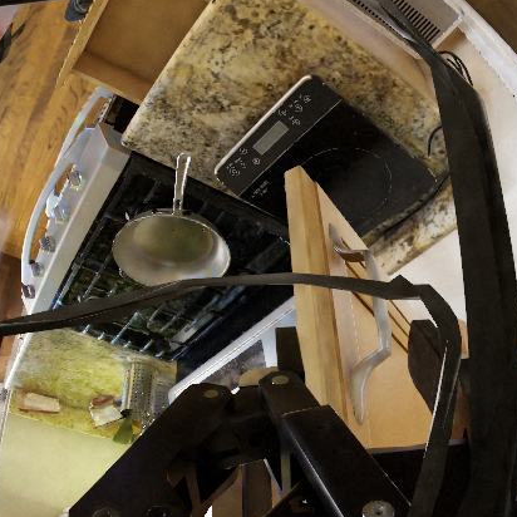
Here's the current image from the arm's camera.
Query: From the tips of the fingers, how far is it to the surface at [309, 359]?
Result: Approx. 53 millimetres
